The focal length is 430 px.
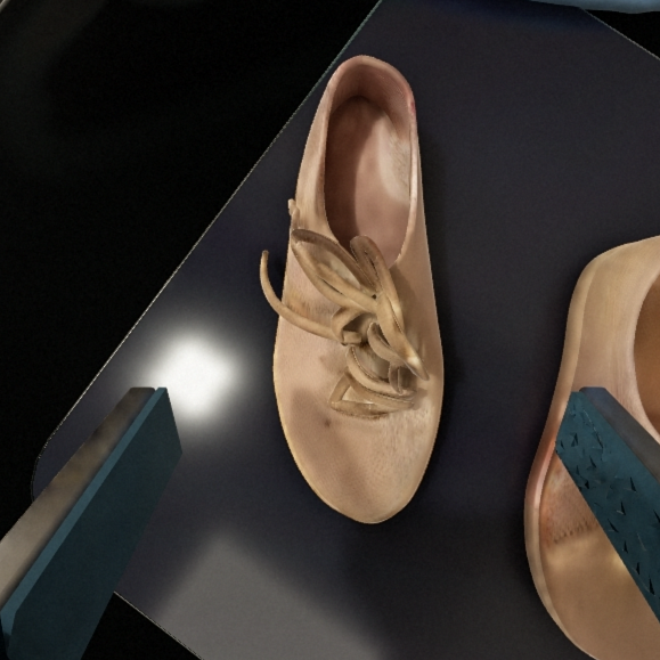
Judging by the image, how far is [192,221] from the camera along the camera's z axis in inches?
8.37

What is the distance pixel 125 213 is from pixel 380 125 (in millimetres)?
126

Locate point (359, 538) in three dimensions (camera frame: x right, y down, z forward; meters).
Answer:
(0.013, 0.093, 0.188)

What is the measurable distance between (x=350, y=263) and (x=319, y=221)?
2.8 cm

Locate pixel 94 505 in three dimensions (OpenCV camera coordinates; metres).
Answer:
(-0.039, 0.029, 0.073)

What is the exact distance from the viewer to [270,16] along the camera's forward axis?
223mm

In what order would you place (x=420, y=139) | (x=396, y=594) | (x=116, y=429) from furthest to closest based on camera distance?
(x=420, y=139), (x=396, y=594), (x=116, y=429)

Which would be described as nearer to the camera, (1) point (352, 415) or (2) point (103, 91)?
(1) point (352, 415)

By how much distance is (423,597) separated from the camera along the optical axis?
183 millimetres

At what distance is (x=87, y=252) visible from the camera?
0.701 ft

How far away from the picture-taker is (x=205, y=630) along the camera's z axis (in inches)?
7.35

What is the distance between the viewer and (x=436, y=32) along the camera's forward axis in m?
0.21

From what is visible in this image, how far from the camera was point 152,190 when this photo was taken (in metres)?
0.21

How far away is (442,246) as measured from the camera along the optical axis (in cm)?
20.1

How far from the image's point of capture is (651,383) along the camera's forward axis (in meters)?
0.18

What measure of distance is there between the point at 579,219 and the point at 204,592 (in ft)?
0.79

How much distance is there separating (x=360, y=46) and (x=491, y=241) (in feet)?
0.37

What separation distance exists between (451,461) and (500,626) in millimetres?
74

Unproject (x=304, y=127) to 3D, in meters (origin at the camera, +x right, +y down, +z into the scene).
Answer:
(-0.011, -0.096, 0.212)

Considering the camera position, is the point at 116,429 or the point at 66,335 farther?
the point at 66,335

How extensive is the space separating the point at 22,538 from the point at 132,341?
0.15 meters

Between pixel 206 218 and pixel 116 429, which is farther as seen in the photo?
pixel 206 218

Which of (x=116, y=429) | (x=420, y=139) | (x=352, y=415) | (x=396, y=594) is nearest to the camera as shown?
(x=116, y=429)
